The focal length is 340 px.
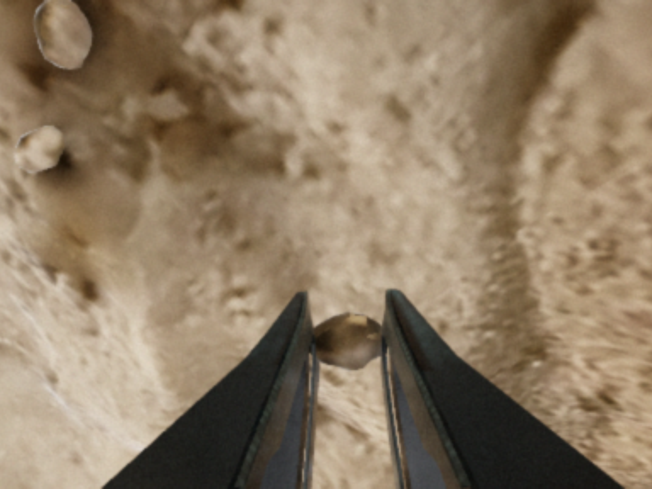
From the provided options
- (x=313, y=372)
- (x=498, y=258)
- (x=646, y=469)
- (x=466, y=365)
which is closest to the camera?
(x=466, y=365)

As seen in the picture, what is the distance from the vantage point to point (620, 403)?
188 mm

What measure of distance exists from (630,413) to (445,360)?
21.3cm

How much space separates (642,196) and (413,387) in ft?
0.47

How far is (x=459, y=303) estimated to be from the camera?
6.84 inches

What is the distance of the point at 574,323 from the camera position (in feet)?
0.56

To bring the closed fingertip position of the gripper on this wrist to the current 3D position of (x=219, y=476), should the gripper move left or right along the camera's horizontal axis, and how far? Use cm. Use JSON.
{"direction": "left", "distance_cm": 1.8}

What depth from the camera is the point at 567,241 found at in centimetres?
15.2

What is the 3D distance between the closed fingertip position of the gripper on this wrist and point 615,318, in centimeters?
14.7

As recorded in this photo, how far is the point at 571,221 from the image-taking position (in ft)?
0.49

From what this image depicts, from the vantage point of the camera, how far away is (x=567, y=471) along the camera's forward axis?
0.04 meters

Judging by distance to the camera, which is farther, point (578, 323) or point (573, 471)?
point (578, 323)

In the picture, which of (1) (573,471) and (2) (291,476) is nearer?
(1) (573,471)

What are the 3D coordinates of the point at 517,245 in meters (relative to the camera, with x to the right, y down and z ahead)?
(0.092, 0.001, 0.162)

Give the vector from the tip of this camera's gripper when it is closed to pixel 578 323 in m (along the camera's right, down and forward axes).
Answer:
(0.123, 0.021, 0.072)

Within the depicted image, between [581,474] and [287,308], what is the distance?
63 millimetres

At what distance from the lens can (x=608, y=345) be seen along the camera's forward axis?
168 millimetres

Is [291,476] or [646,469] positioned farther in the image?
[646,469]

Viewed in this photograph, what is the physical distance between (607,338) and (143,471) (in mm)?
205

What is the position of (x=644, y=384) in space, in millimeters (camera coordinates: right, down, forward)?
(166, 73, 173)

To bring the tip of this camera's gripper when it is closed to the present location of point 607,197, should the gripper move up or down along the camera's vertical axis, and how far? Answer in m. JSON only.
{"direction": "up", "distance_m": 0.038}

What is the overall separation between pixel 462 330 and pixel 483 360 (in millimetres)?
24

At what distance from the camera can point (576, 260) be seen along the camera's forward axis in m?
0.15

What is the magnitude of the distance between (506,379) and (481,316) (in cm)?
5.5

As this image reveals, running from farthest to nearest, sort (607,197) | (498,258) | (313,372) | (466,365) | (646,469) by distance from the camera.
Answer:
(646,469) > (498,258) > (607,197) > (313,372) > (466,365)

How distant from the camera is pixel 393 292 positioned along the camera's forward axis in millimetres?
92

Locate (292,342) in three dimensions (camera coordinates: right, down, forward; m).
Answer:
(-0.007, 0.020, 0.069)
